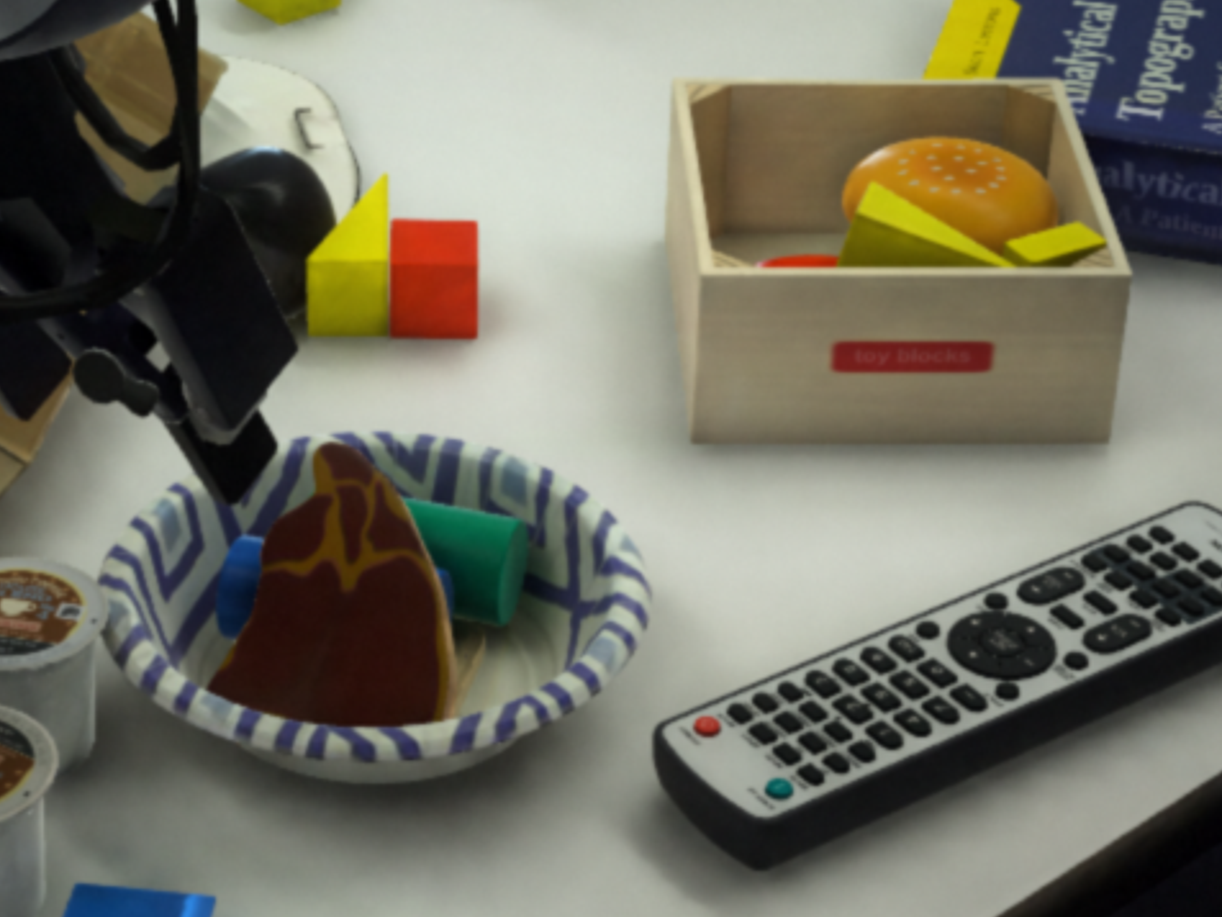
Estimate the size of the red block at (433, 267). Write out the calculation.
Real size ≈ 3.9 cm
Opposite edges: (433, 220), (433, 338)
Size in pixels = 338 - 220 = 118 px
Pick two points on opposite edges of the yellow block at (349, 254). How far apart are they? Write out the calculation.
Real size ≈ 2.4 cm
Opposite edges: (313, 254), (387, 254)
Size in pixels = 387 - 313 = 74 px
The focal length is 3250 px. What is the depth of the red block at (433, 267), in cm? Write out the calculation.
Depth = focal length * real size / size in pixels = 3250 * 3.9 / 118 = 107.4 cm
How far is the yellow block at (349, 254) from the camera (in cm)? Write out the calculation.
Depth = focal length * real size / size in pixels = 3250 * 2.4 / 74 = 105.4 cm
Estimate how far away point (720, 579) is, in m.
0.952
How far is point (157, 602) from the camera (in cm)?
89.2
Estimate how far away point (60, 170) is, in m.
0.721
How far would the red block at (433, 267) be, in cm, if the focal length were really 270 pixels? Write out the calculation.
Depth = focal length * real size / size in pixels = 270 * 3.9 / 118 = 8.9 cm
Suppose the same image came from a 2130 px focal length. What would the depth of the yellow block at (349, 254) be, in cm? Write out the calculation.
Depth = focal length * real size / size in pixels = 2130 * 2.4 / 74 = 69.1 cm
